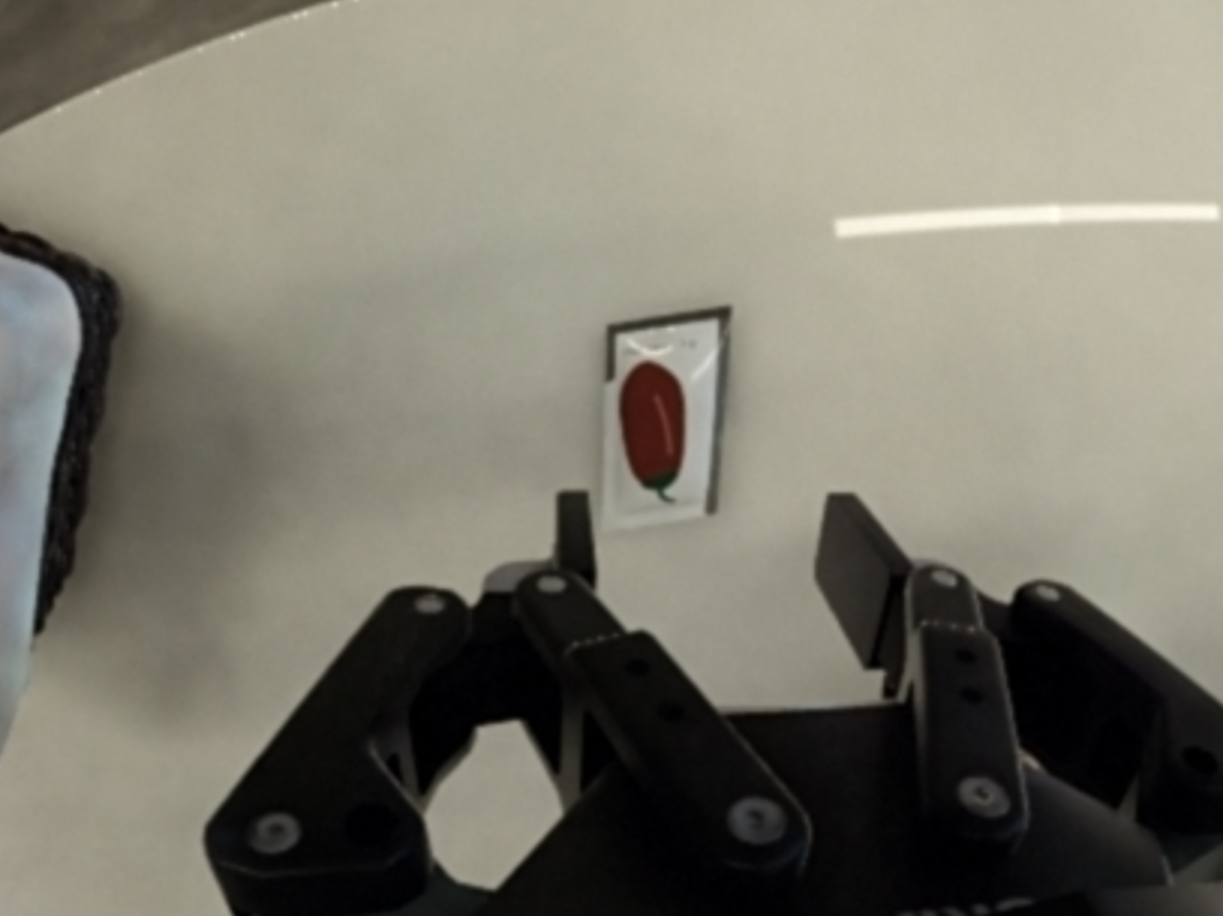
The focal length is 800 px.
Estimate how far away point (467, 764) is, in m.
0.29
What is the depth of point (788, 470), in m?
0.24
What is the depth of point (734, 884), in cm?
6.9
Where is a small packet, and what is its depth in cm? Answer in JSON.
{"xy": [656, 361], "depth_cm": 21.9}
